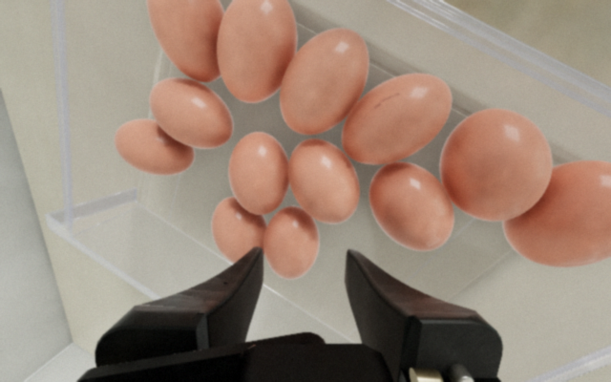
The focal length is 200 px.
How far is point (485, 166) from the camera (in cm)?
9.1
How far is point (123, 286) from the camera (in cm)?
31.9
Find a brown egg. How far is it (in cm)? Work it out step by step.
Pixel: (293, 223)
Endpoints: (291, 206), (291, 279)
Span in the image = 279 - 206 = 73 px
True span: about 5.3 cm
Depth = focal length * true span / span in the image = 200 * 5.3 / 73 = 14.5 cm
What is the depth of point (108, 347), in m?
0.046
